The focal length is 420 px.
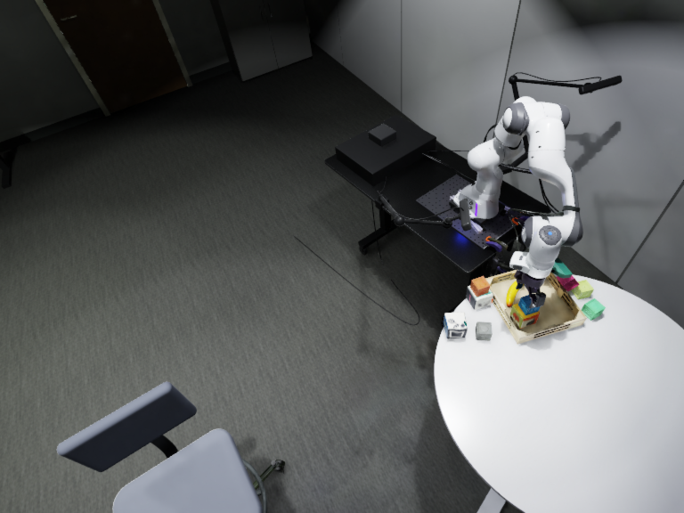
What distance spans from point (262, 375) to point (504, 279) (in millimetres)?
1497

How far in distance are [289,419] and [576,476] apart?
1.439 meters

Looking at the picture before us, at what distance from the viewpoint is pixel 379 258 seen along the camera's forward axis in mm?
2947

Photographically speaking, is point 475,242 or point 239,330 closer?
point 475,242

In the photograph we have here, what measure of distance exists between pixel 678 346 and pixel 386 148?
5.283 ft

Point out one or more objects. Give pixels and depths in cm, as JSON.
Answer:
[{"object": "black white block", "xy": [470, 295], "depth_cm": 173.9}, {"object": "chair", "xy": [213, 486], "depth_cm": 160.5}]

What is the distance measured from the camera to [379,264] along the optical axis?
2916 mm

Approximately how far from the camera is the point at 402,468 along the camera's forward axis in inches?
81.92

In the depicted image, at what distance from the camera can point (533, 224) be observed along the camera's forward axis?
54.18 inches

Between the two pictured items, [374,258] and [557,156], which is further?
[374,258]

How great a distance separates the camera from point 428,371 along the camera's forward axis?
238.1 centimetres

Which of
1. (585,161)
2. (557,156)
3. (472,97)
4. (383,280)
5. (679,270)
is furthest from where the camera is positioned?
(472,97)

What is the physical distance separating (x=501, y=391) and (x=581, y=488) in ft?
1.189

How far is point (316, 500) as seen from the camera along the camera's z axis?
2037mm

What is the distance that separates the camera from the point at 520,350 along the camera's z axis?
1.625 m

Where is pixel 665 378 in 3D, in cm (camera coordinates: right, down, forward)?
(116.4, 43.7, 149.4)

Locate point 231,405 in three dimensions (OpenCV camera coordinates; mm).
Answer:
(-640, 861, 2396)

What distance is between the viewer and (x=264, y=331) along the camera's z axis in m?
2.682
